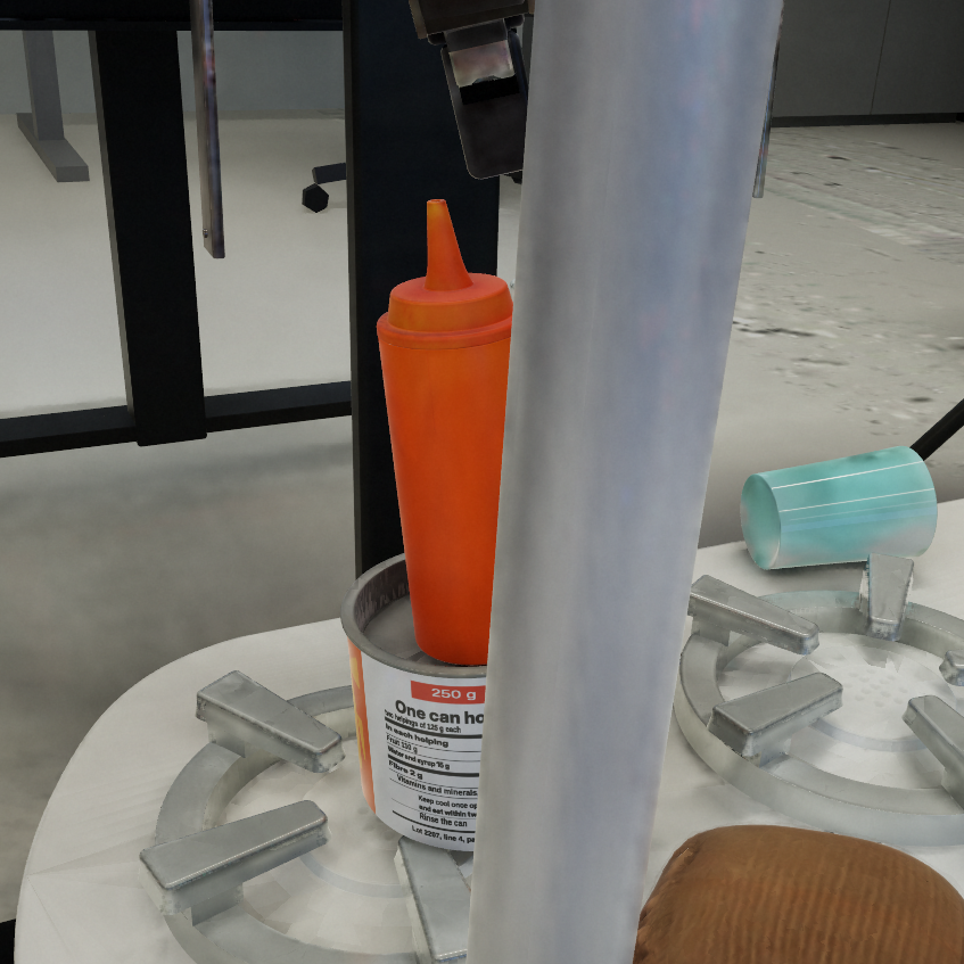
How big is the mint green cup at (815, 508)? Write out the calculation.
Actual size ≈ 7.8 cm
Endpoints: (741, 515), (936, 499)
Size in pixels = √((936 − 741)² + (515 − 499)²) = 196 px
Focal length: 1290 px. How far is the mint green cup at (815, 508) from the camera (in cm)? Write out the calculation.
Distance = focal length × actual size ÷ size in pixels = 1290 × 7.8 ÷ 196 = 51.3 cm
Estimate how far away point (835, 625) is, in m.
0.48
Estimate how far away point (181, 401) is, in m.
1.51
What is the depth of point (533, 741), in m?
0.16
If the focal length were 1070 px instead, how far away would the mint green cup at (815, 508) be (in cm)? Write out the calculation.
Distance = focal length × actual size ÷ size in pixels = 1070 × 7.8 ÷ 196 = 42.6 cm
